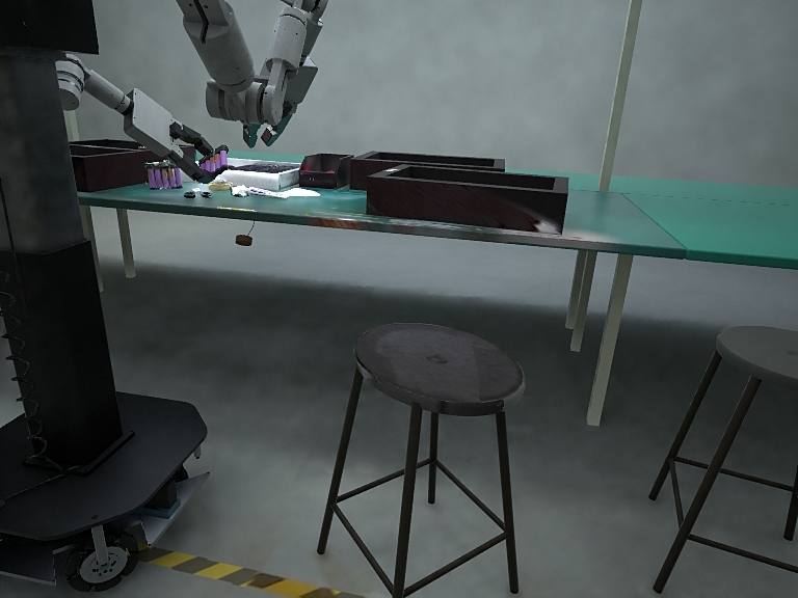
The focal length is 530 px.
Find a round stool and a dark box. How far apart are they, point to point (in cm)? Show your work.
Round stool: at (444, 365), depth: about 107.9 cm
Dark box: at (415, 191), depth: about 155.6 cm
Gap in the image plane: about 45.0 cm
Depth gap = 155.6 - 107.9 = 47.7 cm
Total distance = sqrt(gap in the image plane^2 + depth gap^2) = sqrt(45.0^2 + 47.7^2) = 65.6 cm
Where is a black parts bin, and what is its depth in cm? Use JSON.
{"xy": [319, 162], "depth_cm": 221.5}
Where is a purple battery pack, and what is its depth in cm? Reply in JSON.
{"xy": [218, 165], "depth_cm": 163.8}
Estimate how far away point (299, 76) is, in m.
1.449
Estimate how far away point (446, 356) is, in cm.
111.8
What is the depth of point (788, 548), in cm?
144.3
